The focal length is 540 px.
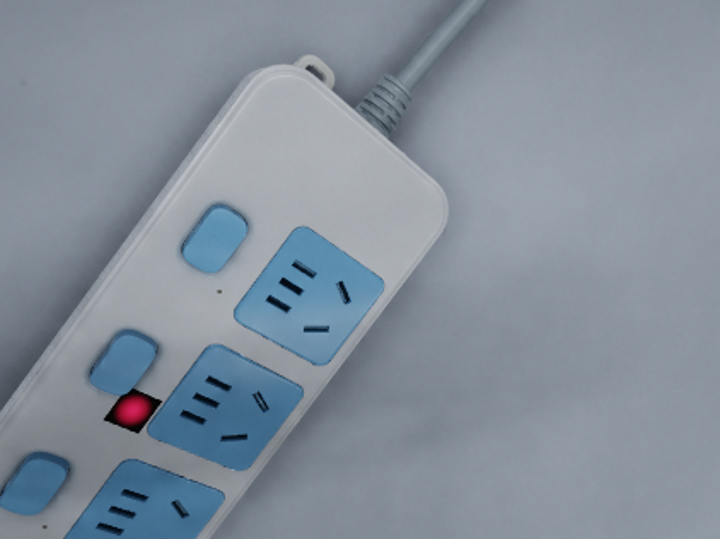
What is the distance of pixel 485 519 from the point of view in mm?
256

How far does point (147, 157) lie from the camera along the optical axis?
0.549ft

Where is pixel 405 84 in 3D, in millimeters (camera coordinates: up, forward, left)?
(55, 162, -14)

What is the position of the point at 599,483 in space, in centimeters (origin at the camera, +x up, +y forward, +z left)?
(-11.3, 27.3, -12.7)

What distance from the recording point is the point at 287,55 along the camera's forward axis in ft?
0.55

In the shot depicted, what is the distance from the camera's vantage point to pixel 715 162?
0.23m

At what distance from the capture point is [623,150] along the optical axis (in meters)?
0.21

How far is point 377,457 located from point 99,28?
0.18 metres

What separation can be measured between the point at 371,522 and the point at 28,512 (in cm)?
13.2

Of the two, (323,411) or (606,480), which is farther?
(606,480)

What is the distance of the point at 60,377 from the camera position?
0.15 meters

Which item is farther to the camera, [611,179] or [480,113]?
[611,179]

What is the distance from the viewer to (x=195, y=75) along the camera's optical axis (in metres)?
0.16

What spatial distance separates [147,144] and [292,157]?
4.7 cm

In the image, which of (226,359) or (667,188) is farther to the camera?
(667,188)

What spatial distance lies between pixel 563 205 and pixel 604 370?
90mm

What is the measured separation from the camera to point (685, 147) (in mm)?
222
